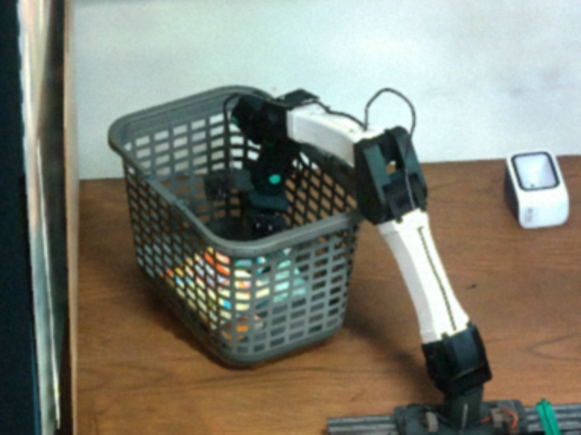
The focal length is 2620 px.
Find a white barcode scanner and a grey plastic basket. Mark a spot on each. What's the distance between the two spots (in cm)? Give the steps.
White barcode scanner: at (533, 181), depth: about 455.1 cm
Grey plastic basket: at (320, 323), depth: about 417.2 cm
Gap in the image plane: about 45.0 cm
Depth gap = 455.1 - 417.2 = 37.9 cm
Distance = sqrt(gap in the image plane^2 + depth gap^2) = sqrt(45.0^2 + 37.9^2) = 58.8 cm
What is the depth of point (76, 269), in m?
4.35
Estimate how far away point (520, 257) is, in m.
4.44
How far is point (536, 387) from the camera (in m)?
4.13
